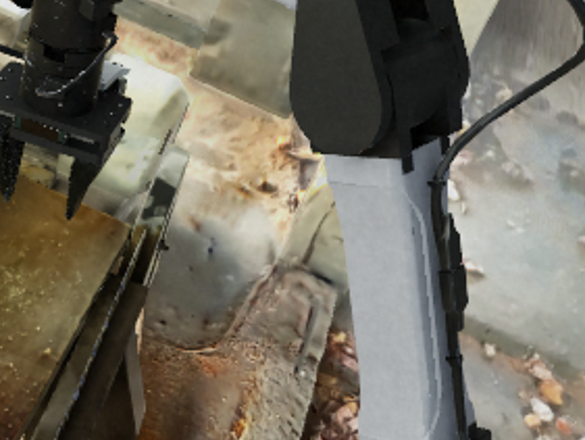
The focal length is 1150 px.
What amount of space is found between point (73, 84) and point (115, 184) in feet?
4.346

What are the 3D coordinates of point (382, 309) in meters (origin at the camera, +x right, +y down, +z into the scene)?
(0.052, 0.052, 0.678)

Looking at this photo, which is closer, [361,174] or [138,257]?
[361,174]

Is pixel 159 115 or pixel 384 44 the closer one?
pixel 384 44

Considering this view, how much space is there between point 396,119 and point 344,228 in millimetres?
85

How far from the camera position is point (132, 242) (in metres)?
1.007

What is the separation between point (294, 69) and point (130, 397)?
426 millimetres

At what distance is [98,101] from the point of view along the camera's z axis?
85.7cm

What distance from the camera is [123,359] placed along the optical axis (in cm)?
94.3

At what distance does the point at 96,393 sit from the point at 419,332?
301mm

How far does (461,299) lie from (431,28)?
157 mm

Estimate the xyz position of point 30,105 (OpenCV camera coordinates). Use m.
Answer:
(-0.191, -0.083, 0.824)

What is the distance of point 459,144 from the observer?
0.645m

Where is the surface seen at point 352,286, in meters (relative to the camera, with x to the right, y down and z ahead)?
(0.036, 0.040, 0.688)

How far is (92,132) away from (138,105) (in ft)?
4.048

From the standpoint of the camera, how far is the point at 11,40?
2.011 metres

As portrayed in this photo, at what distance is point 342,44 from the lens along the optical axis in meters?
0.610

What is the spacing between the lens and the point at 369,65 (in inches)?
23.73

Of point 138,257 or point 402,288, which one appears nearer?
point 402,288

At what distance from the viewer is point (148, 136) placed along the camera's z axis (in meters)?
2.033

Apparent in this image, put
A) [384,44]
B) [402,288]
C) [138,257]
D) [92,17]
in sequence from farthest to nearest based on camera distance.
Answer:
[138,257] → [92,17] → [402,288] → [384,44]

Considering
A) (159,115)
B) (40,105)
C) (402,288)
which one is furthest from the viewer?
(159,115)

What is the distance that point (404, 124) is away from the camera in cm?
62.6
